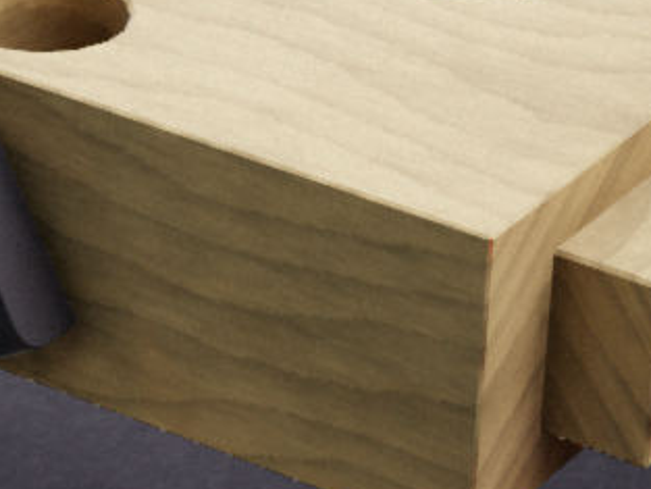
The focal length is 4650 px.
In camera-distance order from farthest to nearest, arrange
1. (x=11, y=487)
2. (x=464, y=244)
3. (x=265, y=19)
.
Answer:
1. (x=11, y=487)
2. (x=265, y=19)
3. (x=464, y=244)

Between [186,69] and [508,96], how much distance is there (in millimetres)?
28

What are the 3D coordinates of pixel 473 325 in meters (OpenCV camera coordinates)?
(0.012, 0.007, 0.386)

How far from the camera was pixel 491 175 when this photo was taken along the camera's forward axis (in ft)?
1.281

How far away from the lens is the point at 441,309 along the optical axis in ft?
1.269

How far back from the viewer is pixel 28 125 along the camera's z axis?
0.404 meters

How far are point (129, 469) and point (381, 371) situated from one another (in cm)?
11.2

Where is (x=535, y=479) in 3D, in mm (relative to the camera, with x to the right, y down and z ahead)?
(18, 20, 403)

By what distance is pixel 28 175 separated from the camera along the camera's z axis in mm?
406

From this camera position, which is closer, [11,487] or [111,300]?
[111,300]

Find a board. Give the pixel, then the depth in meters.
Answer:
[246,152], 0.392 meters

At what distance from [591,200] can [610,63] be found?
0.063 ft

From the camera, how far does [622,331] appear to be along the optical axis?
39.2cm

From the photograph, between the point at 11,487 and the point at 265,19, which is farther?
the point at 11,487

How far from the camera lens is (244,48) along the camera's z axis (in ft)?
1.343

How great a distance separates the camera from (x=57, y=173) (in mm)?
404

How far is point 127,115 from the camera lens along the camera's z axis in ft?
1.304

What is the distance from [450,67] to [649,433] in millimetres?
38
